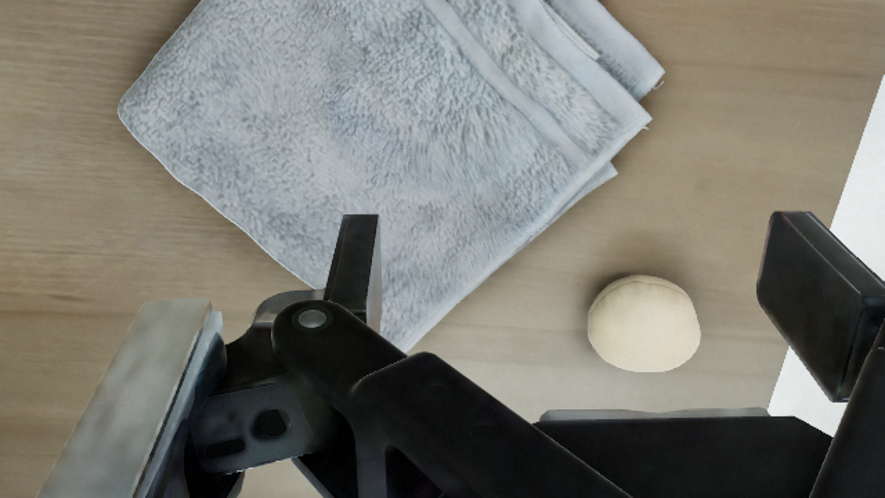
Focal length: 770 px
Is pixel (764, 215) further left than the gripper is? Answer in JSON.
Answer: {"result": false}
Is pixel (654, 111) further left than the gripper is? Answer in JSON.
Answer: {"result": false}
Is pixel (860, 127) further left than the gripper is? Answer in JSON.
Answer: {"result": false}
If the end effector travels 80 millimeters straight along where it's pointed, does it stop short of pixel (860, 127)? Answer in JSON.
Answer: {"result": true}
